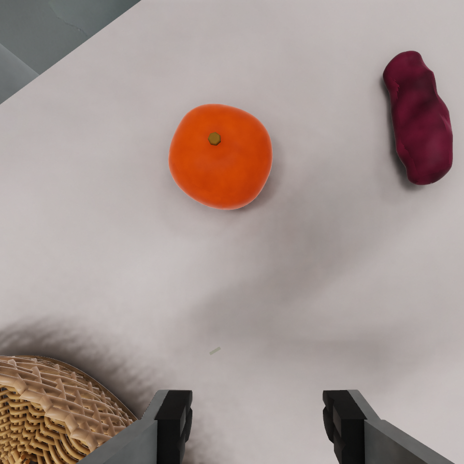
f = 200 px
The orange fruit at (x=211, y=135) lies to the gripper's left.
To point straight at the orange fruit at (x=211, y=135), the robot's hand shifts in its camera picture up.
Along where the gripper points, the separation between its tips and the orange fruit at (x=211, y=135) is 2.8 cm.
